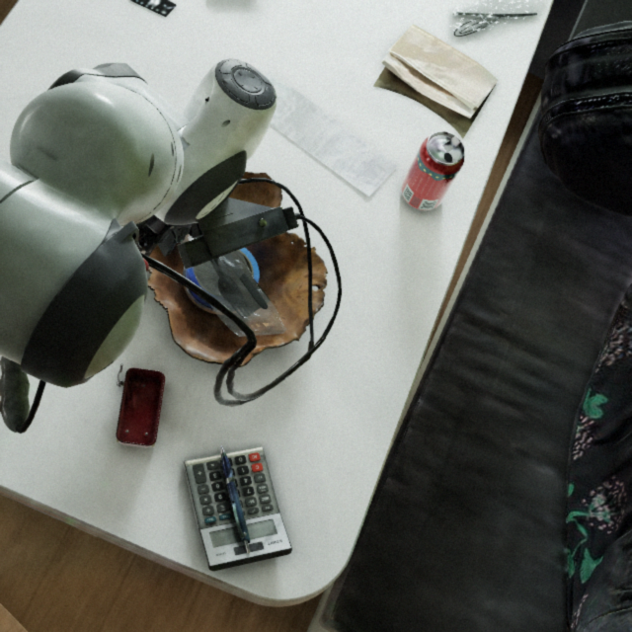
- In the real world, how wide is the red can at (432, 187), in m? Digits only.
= 0.07
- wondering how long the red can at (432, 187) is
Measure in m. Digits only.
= 0.13
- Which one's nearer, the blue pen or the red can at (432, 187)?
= blue pen
